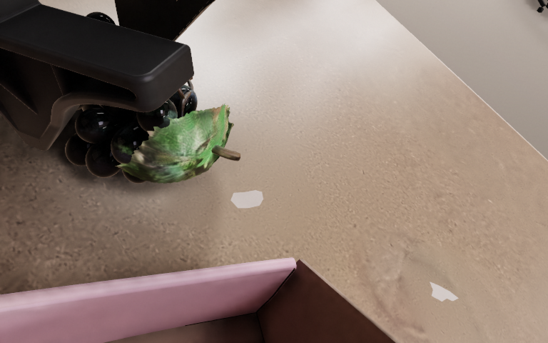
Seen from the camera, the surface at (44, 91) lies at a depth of 14.5 cm.
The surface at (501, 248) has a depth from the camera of 27.9 cm.
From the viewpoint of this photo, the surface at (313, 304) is 14.5 cm away.
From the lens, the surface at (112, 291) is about 12.1 cm away.
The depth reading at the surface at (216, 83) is 27.7 cm.
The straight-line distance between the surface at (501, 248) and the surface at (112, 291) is 26.3 cm.
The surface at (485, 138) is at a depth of 36.0 cm.
